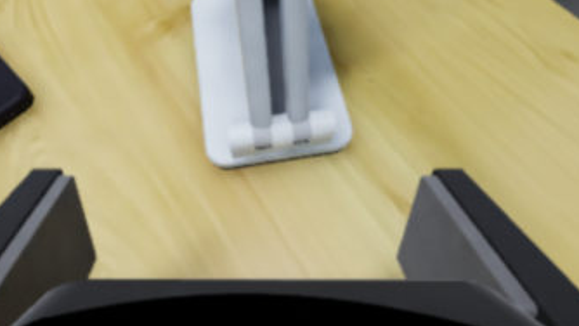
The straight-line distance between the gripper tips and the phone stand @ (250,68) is 2.6 inches.
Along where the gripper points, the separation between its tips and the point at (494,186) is 2.3 inches.
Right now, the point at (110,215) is 3.8 inches from the gripper tips.
